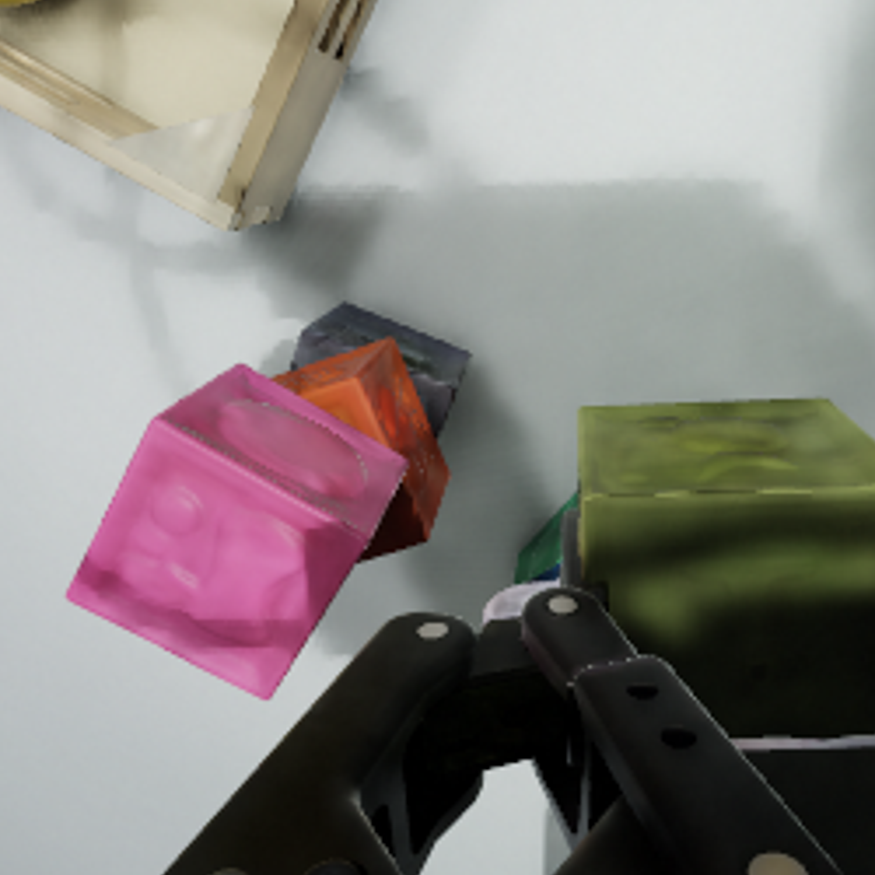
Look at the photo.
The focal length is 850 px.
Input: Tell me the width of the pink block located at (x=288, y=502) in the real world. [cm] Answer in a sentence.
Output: Edge to edge, the pink block located at (x=288, y=502) spans 5.4 centimeters.
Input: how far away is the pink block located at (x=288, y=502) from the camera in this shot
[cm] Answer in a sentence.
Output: From where the picture was taken, the pink block located at (x=288, y=502) is about 19.1 centimeters away.
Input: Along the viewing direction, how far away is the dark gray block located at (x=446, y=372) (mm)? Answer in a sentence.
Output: Along the camera's viewing axis, the dark gray block located at (x=446, y=372) is 306 millimeters out.
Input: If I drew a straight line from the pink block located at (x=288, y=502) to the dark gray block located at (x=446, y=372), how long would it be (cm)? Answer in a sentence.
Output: The pink block located at (x=288, y=502) and the dark gray block located at (x=446, y=372) sit about 12.4 centimeters from each other.
